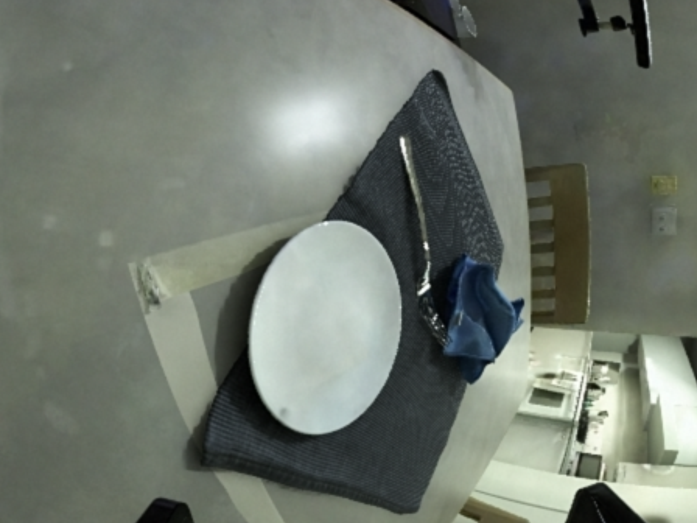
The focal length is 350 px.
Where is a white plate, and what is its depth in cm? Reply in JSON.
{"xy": [310, 330], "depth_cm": 20.6}
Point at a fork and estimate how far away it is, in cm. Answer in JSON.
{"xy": [422, 291], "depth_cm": 32.2}
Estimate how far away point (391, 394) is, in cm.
29.2
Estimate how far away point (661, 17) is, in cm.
79.2
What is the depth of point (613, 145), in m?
1.13
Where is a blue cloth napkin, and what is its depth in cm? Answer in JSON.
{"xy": [489, 310], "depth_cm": 36.2}
